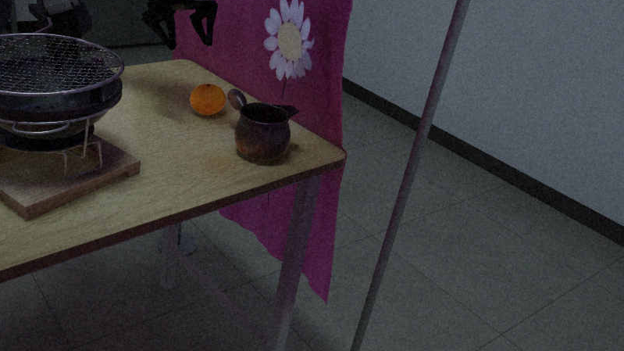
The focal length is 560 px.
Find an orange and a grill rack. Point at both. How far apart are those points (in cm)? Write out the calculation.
Orange: pixel (209, 102), depth ≈ 116.6 cm
Grill rack: pixel (100, 84), depth ≈ 81.4 cm
Gap in the image plane ≈ 12.6 cm
Depth gap = 116.6 − 81.4 = 35.2 cm
Straight-line distance = √(gap in the image plane² + depth gap²) = √(12.6² + 35.2²) = 37.4 cm
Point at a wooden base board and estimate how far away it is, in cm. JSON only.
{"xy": [23, 198], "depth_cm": 81.2}
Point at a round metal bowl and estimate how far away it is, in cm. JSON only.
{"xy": [57, 112], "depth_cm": 78.3}
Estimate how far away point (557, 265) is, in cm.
221.8
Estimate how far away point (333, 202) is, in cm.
122.6
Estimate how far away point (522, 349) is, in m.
1.784
